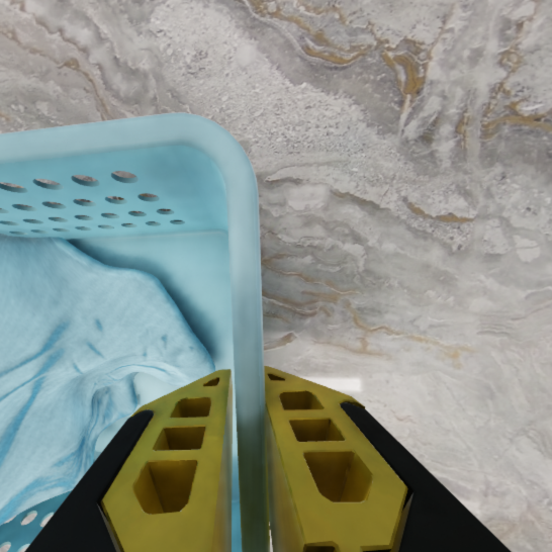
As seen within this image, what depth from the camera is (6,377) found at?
0.09 m

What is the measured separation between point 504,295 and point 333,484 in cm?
16.2

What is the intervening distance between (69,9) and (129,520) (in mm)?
258

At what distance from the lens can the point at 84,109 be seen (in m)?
0.13

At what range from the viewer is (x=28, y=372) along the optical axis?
9.2 cm

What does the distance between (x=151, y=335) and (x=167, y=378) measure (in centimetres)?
3.0

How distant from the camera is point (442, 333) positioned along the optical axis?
16.1cm

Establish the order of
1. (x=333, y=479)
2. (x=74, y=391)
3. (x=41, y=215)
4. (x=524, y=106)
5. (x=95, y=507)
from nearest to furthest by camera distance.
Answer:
(x=95, y=507) → (x=333, y=479) → (x=41, y=215) → (x=74, y=391) → (x=524, y=106)

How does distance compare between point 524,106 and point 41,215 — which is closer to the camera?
point 41,215

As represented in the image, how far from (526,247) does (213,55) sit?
0.21m

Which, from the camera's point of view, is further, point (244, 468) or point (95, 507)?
point (244, 468)

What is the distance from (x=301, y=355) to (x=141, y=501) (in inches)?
4.78

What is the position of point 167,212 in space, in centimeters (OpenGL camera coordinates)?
(-5.7, 3.1, -10.5)

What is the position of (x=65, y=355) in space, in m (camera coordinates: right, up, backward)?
(-0.121, -0.045, -0.103)

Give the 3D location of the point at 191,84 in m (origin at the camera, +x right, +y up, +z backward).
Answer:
(-0.058, 0.118, -0.140)

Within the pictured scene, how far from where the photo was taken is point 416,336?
16.0 cm

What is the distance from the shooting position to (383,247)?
0.16 m

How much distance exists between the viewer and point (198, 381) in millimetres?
73

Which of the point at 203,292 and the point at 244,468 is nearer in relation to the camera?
the point at 244,468

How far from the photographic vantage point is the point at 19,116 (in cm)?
12.6

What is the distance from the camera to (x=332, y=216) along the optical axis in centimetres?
15.2

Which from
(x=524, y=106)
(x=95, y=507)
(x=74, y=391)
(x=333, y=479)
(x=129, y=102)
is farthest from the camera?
(x=524, y=106)

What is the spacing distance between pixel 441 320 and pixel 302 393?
0.12 metres
